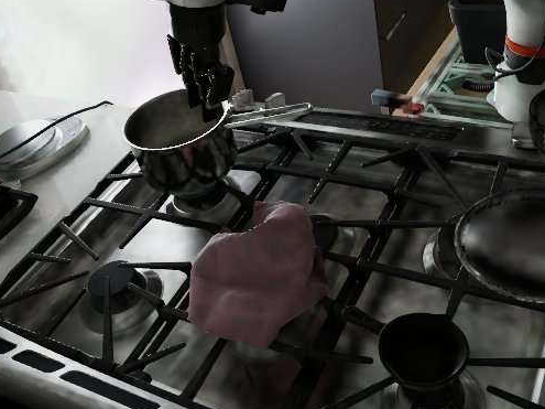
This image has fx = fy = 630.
Quick one: depth of the kitchen scale at x=45, y=151, in centimetres? Reply in plain English. Answer: The camera is separated from the kitchen scale at x=45, y=151 by 123.0 centimeters.
Quick one: depth of the silver pot at x=163, y=146, in centimetres? Reply in plain English. Answer: The camera is separated from the silver pot at x=163, y=146 by 108.9 centimeters.
Quick one: depth of the shiny silver disc at x=536, y=260, in centimetres? Reply in plain English. Answer: The camera is separated from the shiny silver disc at x=536, y=260 by 32.0 centimeters.
Quick one: depth of the point at x=305, y=330, in centimetres? Reply in plain English. Answer: The camera is separated from the point at x=305, y=330 by 84.9 centimeters.
Quick one: depth of the pink cloth at x=229, y=271, in centimetres? Reply in plain English. Answer: The camera is separated from the pink cloth at x=229, y=271 by 80.3 centimeters.
